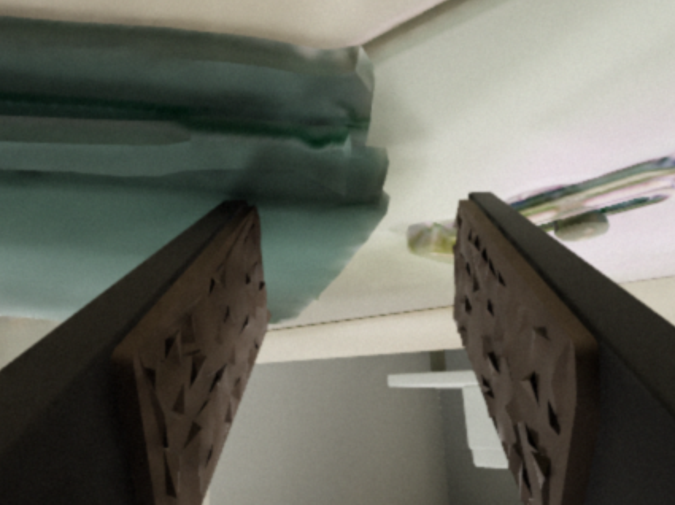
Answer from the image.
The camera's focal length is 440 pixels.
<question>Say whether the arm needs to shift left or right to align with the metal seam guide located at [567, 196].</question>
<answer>Right.</answer>
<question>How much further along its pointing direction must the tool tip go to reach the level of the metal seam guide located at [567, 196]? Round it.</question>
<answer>2 cm.</answer>
